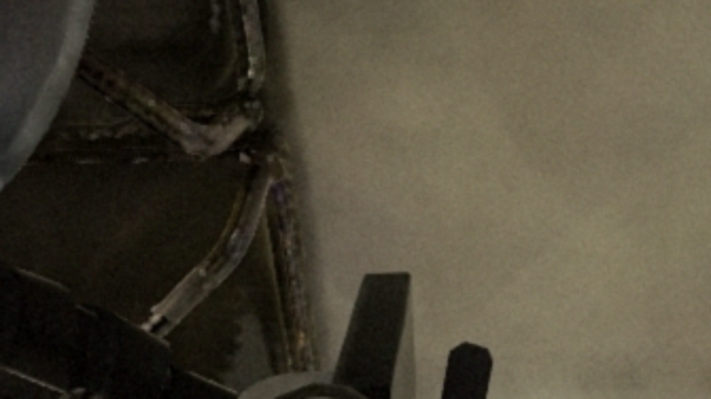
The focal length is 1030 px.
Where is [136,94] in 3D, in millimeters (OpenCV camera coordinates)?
(-49, -23, 248)

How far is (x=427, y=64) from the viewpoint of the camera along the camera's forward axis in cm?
27.5

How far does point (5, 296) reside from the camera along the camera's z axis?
133 mm

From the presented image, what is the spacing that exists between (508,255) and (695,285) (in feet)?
0.20

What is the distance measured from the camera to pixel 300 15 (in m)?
0.27

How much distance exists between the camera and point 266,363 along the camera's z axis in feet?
1.18

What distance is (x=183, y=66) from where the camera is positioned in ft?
0.99

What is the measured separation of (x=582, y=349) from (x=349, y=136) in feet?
0.34

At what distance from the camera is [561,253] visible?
0.30m

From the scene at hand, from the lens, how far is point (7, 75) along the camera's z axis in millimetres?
217

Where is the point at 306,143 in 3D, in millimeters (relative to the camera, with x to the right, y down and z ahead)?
(-13, -15, 290)

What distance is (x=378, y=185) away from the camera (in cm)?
29.5

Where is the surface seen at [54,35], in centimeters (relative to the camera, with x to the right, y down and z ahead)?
(-5.4, -2.9, 20.1)

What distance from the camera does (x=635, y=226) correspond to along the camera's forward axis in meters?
0.30

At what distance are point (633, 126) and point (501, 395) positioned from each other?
10.4 centimetres
